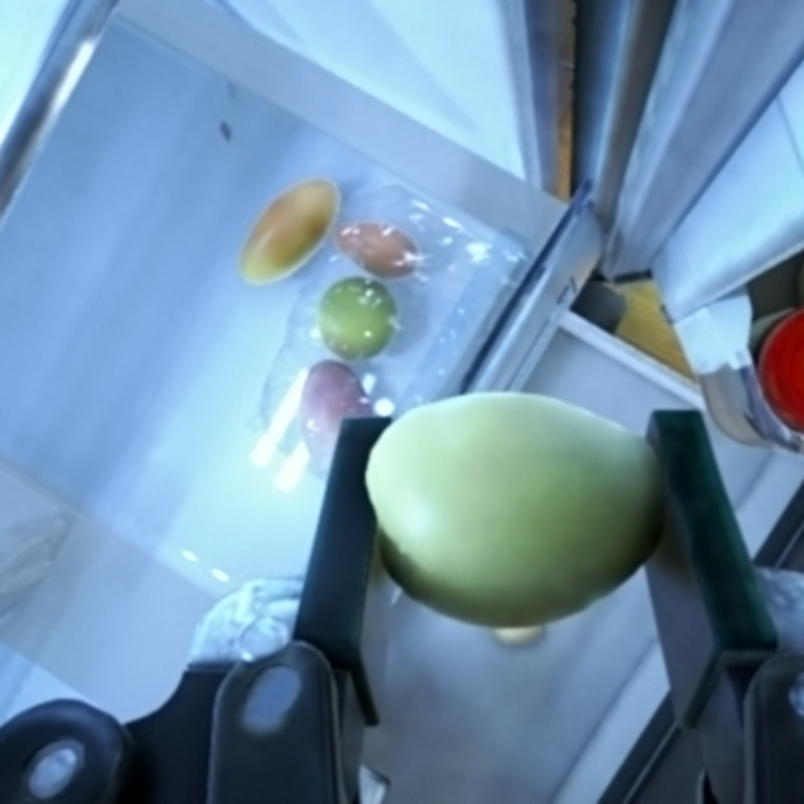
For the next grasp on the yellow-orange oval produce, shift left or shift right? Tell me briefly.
My answer: left.
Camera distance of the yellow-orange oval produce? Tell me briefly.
The camera is 0.476 m from the yellow-orange oval produce.
